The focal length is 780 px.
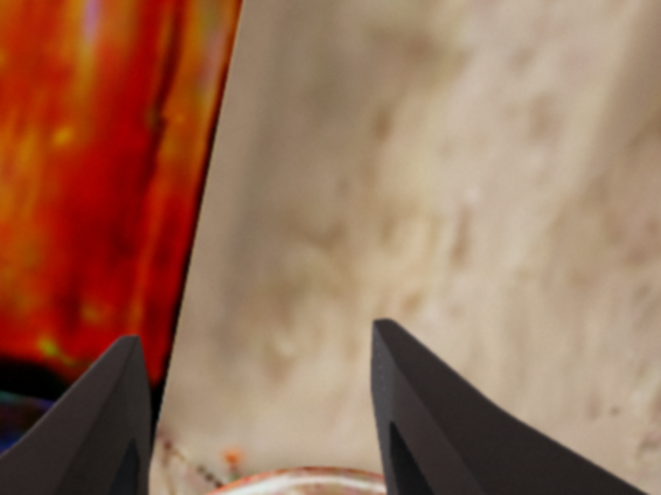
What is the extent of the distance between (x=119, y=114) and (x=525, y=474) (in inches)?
4.10

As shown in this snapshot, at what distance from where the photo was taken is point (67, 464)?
7.3 centimetres

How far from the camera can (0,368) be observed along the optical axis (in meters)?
0.164

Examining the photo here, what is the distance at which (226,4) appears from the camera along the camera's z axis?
0.139 metres

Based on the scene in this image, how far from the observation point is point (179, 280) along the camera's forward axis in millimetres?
159

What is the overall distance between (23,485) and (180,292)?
91 millimetres

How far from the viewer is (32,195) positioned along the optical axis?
15.0cm

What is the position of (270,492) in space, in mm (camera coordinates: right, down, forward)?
(-16, 64, 206)

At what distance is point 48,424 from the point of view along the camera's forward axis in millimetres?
82

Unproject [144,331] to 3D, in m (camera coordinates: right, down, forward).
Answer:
(-0.039, 0.018, 0.163)

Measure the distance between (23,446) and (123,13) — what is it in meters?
0.088

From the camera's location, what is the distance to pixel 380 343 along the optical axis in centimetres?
10.8

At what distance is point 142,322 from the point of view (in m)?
0.162

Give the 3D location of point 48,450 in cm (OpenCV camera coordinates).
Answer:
(-2.8, 2.0, 7.6)

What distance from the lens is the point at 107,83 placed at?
5.63 inches
